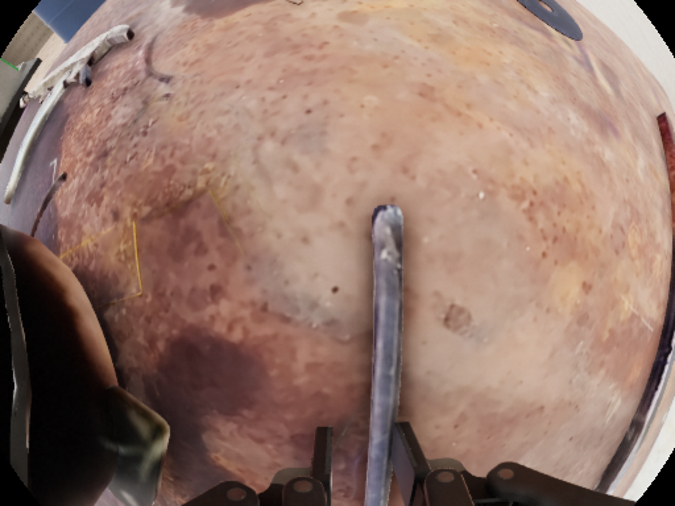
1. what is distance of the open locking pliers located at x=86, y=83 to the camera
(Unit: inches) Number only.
4.8
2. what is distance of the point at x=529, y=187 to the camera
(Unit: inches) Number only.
4.7
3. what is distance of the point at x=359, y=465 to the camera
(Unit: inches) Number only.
4.1
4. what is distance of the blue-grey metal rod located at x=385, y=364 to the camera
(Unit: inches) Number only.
3.9
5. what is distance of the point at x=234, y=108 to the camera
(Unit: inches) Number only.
4.9
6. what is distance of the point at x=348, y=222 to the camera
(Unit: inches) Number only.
4.6
